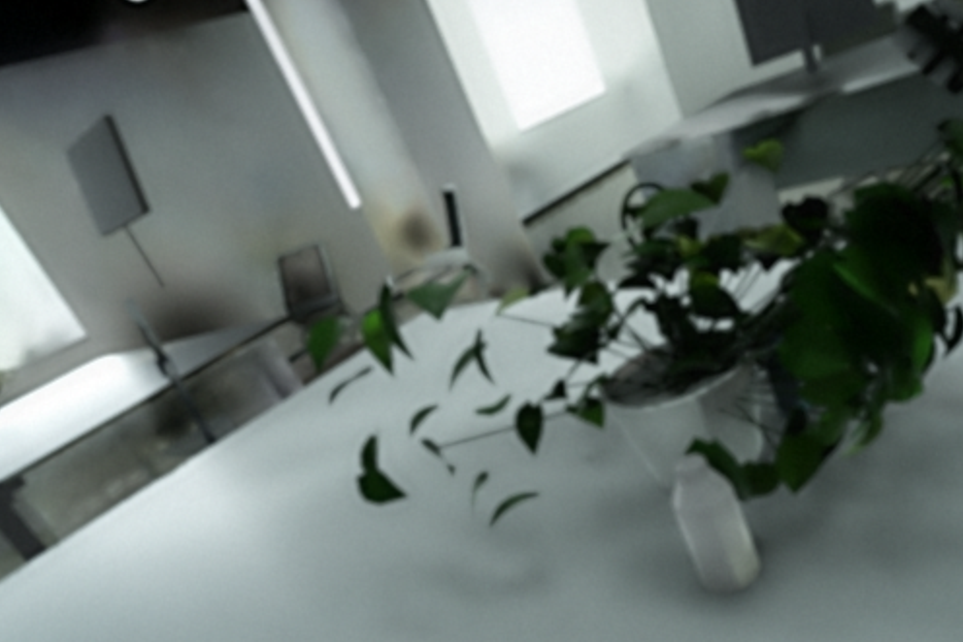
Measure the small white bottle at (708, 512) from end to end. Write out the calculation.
True span ≈ 11.5 cm
Endpoints: (687, 455), (737, 589)
Span in the image = √((737 − 687)² + (589 − 455)²) = 143 px
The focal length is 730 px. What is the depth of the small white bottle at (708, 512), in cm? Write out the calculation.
Depth = focal length × true span ÷ span in the image = 730 × 11.5 ÷ 143 = 58.7 cm
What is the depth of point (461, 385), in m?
1.31
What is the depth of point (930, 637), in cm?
47.4
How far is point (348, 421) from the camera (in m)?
1.37
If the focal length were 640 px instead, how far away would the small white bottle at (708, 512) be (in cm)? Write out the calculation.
Depth = focal length × true span ÷ span in the image = 640 × 11.5 ÷ 143 = 51.5 cm
